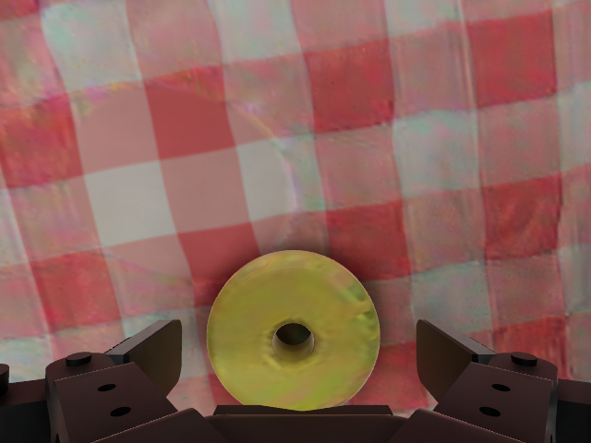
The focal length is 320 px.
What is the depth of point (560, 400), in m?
0.07
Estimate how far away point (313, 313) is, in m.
0.12
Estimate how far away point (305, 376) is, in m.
0.12
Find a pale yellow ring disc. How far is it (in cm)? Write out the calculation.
Location: (306, 386)
Edges: (206, 330), (379, 330)
Span in pixels = 379 - 206 = 173 px
Actual span ~ 6.6 cm
Depth = focal length * actual span / span in pixels = 320 * 6.6 / 173 = 12.2 cm
